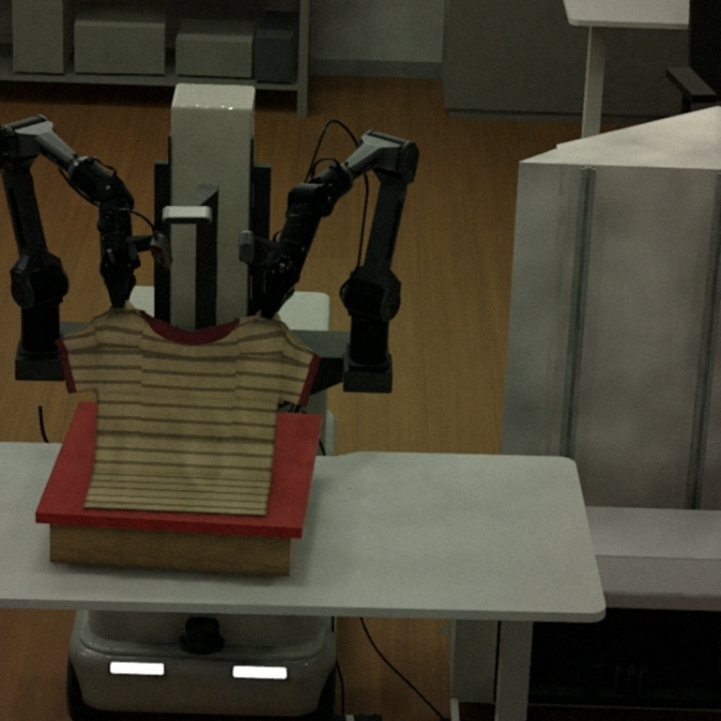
Input: Which is nearer to the camera, would you say: the spot at pixel 18,681 or the board near 196,533?
[A] the spot at pixel 18,681 [B] the board near 196,533
Output: B
Input: quick q: the spot at pixel 381,198 under 30 ft from the cam?
[A] Yes [B] No
Output: A
Input: How far is the spot at pixel 381,198 to the board near 196,533?
[A] 2.6 ft [B] 6.3 ft [C] 9.9 ft [D] 4.1 ft
Output: A
